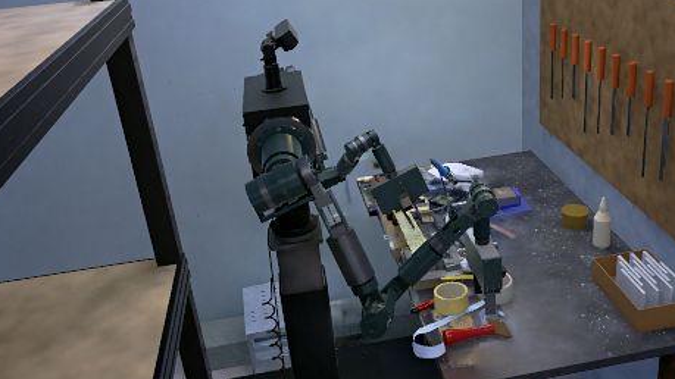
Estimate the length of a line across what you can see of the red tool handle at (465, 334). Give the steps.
Physical size: about 13.5 cm
Edge pixels: (442, 338), (495, 330)
Apparent size = sqrt((495 - 442)^2 + (338 - 330)^2) = 54 px
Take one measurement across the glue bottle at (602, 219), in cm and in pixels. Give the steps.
Physical size: about 15.4 cm
Edge pixels: (600, 248), (604, 198)
Apparent size = sqrt((604 - 600)^2 + (248 - 198)^2) = 50 px
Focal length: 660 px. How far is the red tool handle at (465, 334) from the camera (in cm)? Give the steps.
Depth = focal length * physical size / apparent size = 660 * 13.5 / 54 = 165.0 cm
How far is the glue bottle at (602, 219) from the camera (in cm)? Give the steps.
Depth = focal length * physical size / apparent size = 660 * 15.4 / 50 = 203.3 cm
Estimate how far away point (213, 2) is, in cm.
246.0
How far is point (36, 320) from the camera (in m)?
1.013
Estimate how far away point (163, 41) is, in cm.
247.9
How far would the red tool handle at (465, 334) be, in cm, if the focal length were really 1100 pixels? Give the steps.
Depth = focal length * physical size / apparent size = 1100 * 13.5 / 54 = 275.0 cm
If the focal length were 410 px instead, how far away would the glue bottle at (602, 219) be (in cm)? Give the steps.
Depth = focal length * physical size / apparent size = 410 * 15.4 / 50 = 126.3 cm
